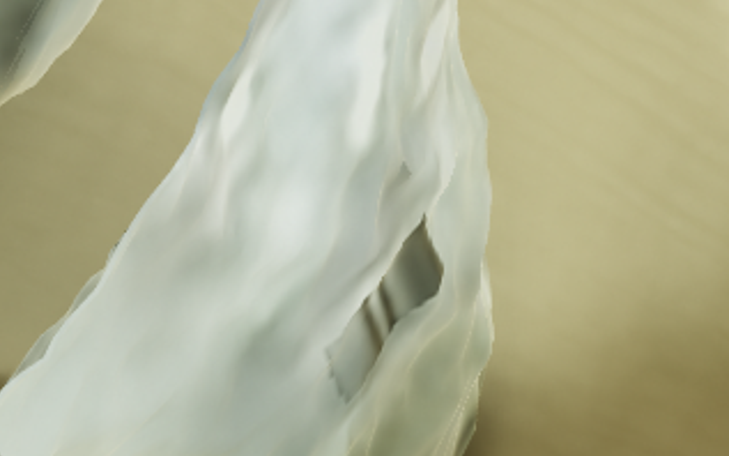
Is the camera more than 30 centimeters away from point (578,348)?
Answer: Yes
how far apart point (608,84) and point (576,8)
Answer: Going straight from point (608,84) to point (576,8) covers 2.1 centimeters.
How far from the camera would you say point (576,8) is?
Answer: The distance between the lens and point (576,8) is 79.8 centimeters.
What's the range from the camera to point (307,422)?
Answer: The distance from the camera to point (307,422) is 63.4 centimeters.
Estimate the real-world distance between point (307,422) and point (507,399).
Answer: The distance separating point (307,422) and point (507,399) is roughly 11.3 centimeters.
